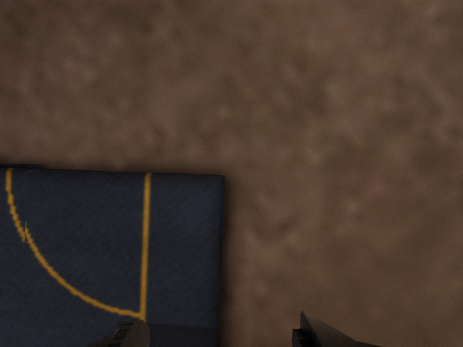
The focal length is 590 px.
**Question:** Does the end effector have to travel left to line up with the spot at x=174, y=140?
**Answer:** yes

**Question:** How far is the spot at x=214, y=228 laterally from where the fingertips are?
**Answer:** 0.4 cm left

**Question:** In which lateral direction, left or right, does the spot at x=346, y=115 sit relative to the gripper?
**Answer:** right

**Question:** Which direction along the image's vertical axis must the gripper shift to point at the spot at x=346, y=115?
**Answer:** up

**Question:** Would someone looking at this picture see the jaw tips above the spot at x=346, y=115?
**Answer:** no

